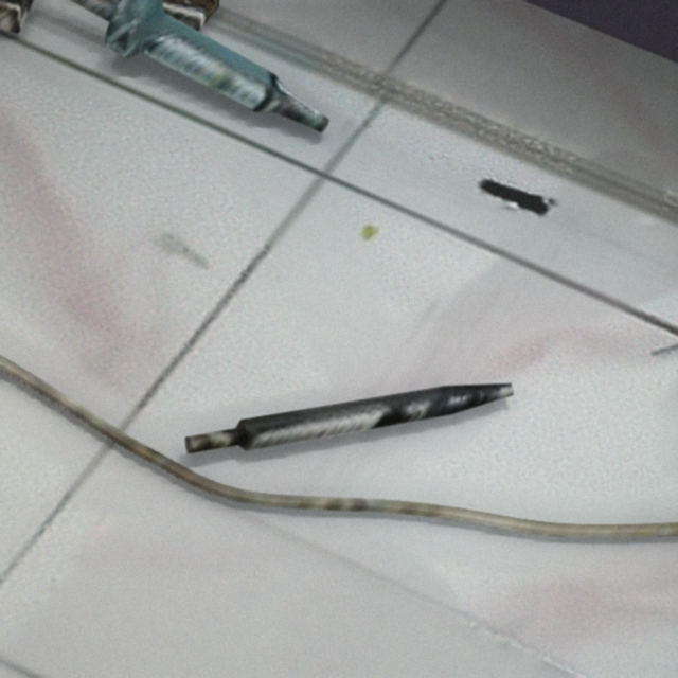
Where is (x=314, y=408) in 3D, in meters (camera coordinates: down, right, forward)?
(0.031, -0.011, 1.118)

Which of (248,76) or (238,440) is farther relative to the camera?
(248,76)

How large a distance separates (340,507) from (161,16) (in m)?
0.301

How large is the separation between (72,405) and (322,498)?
0.123 meters

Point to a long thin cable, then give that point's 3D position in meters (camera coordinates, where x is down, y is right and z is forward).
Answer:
[59,396], at (0.026, -0.126, 1.121)

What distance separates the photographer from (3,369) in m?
1.131

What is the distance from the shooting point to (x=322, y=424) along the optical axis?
1.114 meters

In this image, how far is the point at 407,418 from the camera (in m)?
1.125

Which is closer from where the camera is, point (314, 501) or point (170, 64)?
point (314, 501)

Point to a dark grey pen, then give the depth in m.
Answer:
[255,436], 1.106 m

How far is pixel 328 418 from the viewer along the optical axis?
111.4cm

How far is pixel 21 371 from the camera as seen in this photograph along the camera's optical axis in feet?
3.702

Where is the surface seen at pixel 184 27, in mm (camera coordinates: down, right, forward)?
(-158, -78, 1254)

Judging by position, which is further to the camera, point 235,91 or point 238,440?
point 235,91

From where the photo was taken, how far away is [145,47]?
1254 mm

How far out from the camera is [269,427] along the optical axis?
110.8cm

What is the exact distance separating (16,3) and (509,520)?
1.277ft

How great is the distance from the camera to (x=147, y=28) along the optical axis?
1.251 m

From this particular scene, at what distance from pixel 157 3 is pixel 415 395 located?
26.8 cm
